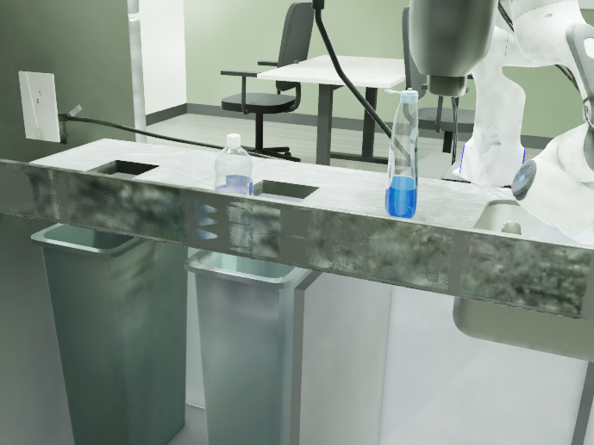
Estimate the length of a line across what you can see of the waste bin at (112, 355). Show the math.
True size ≈ 34.4 cm
Edges: (60, 359), (187, 333)
Size in the image = √((187 - 60)² + (359 - 333)²) = 130 px
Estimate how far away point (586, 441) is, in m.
1.633
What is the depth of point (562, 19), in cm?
120.0
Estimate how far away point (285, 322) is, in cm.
141.4
